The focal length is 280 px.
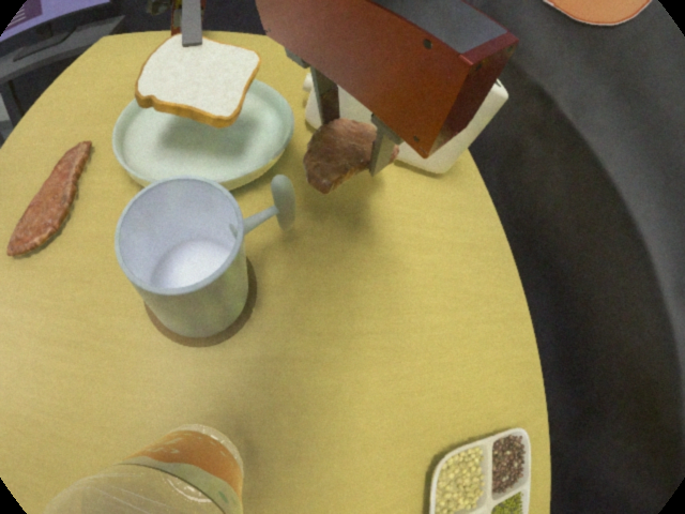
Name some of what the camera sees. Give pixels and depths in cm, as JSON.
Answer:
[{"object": "brown steak", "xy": [329, 156], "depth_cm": 22.8}, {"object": "white divided tray", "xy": [521, 485], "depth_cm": 19.3}, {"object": "pale blue-grey mug", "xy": [192, 260], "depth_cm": 21.2}, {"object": "bread slice", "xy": [221, 74], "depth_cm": 20.6}]

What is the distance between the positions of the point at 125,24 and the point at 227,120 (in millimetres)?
989

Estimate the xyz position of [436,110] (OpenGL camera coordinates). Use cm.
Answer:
(4.1, 6.4, -10.6)

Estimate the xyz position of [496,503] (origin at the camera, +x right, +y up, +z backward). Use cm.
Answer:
(15.7, -25.3, -17.7)

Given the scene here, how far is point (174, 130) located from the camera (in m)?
0.265

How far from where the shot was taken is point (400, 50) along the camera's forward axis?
93 mm

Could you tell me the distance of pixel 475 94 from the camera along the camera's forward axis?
0.341 feet

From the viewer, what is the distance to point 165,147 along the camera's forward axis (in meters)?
0.251

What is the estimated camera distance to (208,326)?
172 millimetres

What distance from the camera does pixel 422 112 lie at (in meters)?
0.115

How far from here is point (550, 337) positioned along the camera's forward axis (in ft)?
1.239

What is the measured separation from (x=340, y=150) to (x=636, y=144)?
1.353 ft

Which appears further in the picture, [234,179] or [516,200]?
[516,200]

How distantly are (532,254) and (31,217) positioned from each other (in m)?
0.698

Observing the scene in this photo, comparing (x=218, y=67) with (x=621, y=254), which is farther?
(x=621, y=254)

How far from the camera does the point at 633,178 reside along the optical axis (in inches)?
8.60

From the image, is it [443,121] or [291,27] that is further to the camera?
[291,27]

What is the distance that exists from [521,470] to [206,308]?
1.170 ft
